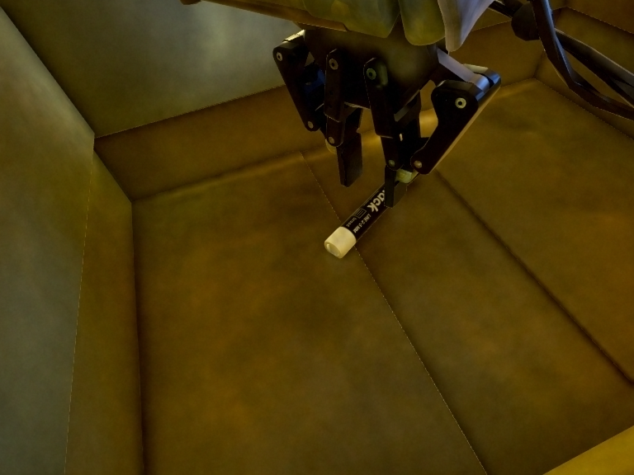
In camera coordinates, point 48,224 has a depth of 18.0cm.
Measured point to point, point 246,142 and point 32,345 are 24.8cm apart.
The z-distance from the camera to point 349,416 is 21.0cm.
